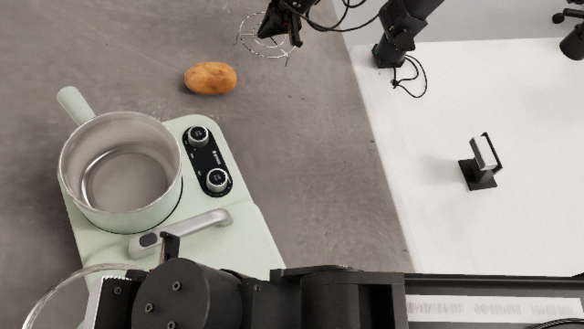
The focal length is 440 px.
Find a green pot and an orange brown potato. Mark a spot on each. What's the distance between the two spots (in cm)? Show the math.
Green pot: at (120, 152), depth ≈ 69.2 cm
Orange brown potato: at (222, 79), depth ≈ 80.7 cm
Gap across the image ≈ 19.7 cm
Depth gap = 80.7 - 69.2 = 11.5 cm
Distance = √(gap across the image² + depth gap²) = √(19.7² + 11.5²) = 22.8 cm
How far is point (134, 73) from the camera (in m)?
0.830
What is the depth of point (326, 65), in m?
0.931
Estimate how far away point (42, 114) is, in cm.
75.8
